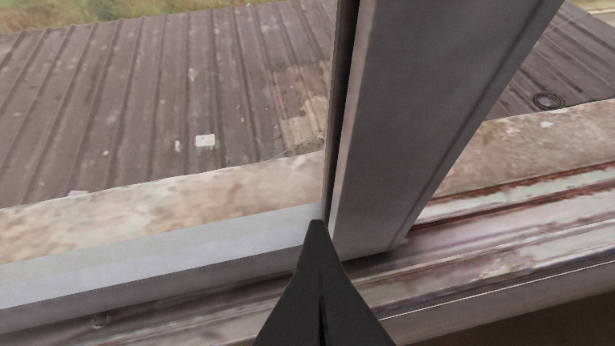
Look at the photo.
- Please compare pixel (x=3, y=289) and pixel (x=371, y=95) and say which is nearer to the camera.
= pixel (x=371, y=95)
- depth of pixel (x=187, y=339) relative to pixel (x=260, y=337), how much more
[centimeters] Digits only.
= 12.4
- Camera-to-pixel (x=499, y=248) range? [centimeters] Digits only.
= 21.8
